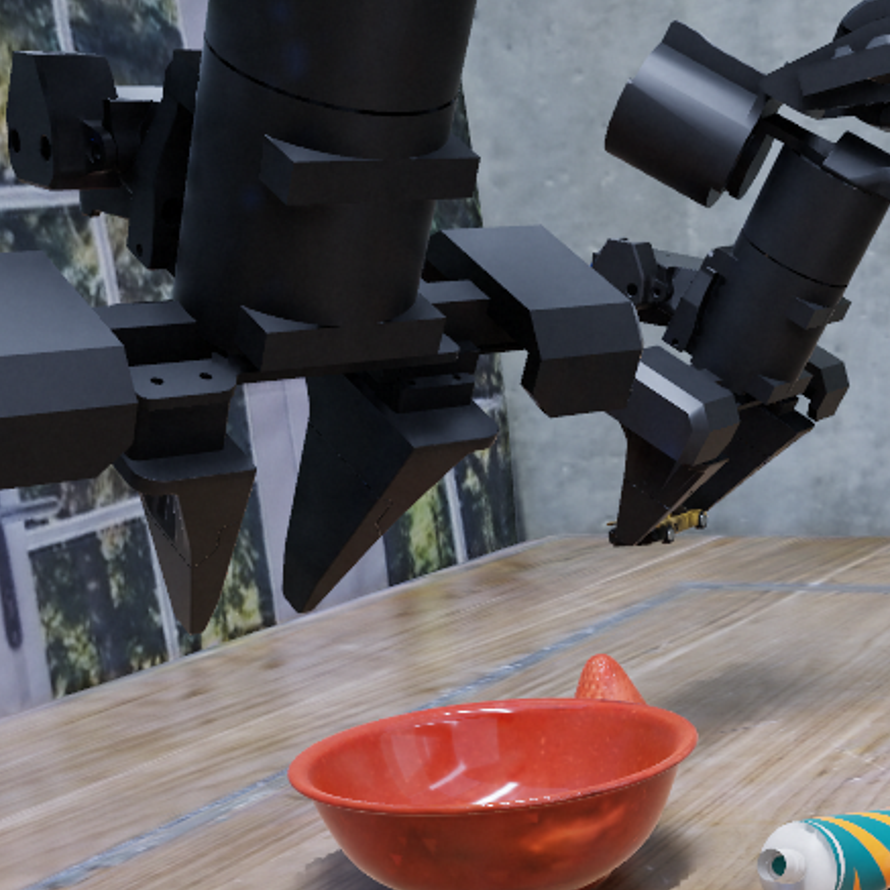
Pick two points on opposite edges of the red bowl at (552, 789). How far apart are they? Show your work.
True size ≈ 13.4 cm
Edges: (321, 820), (669, 791)
Size in pixels = √((669 - 321)² + (820 - 791)²) = 349 px
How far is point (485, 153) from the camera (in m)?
1.659
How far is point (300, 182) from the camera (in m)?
0.403
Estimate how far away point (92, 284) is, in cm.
119.6
